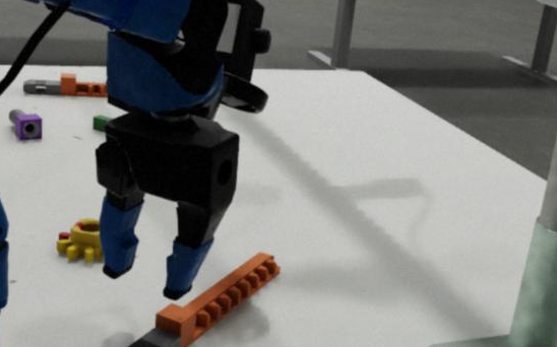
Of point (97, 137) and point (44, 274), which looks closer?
point (44, 274)

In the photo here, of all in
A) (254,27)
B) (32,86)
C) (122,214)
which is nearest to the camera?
(122,214)

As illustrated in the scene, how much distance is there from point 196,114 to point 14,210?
25.4cm

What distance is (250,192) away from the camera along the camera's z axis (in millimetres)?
749

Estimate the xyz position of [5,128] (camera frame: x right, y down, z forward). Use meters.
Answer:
(-0.262, -0.044, 0.837)

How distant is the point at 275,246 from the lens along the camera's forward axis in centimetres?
65.3

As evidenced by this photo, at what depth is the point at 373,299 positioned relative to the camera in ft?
1.927

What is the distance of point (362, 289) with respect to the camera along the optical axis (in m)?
0.600

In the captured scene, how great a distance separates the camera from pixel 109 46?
453 millimetres

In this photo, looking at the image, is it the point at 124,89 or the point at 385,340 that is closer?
the point at 124,89

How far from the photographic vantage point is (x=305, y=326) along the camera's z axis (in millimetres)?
546

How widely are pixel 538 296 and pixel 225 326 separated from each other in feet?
0.639

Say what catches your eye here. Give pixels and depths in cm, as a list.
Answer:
- rack [205,311]: 52.8 cm

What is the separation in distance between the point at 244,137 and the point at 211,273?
307 mm

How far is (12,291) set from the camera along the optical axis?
0.553 metres

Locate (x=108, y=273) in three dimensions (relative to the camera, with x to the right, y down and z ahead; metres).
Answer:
(-0.099, 0.059, 0.504)

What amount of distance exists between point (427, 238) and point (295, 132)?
0.890ft

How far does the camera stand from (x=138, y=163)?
445mm
